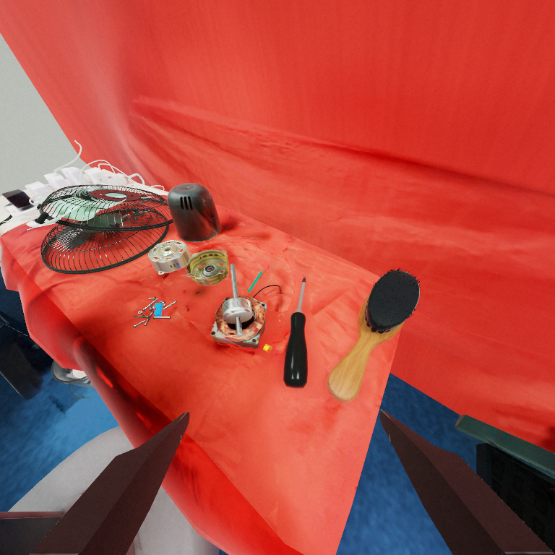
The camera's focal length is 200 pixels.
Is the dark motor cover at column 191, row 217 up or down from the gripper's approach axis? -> Up
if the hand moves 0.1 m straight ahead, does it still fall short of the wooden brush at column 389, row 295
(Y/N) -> Y
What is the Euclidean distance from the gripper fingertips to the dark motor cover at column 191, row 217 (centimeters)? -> 43.0 cm
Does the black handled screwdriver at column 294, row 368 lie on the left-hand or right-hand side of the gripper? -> Right
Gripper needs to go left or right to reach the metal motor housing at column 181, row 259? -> Left
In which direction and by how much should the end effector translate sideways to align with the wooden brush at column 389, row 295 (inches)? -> 6.7 in right
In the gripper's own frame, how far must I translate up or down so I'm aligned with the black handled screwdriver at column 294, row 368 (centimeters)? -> 4.7 cm down
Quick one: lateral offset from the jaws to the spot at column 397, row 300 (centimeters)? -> 17.8 cm right
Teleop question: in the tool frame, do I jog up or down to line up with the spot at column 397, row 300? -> Up
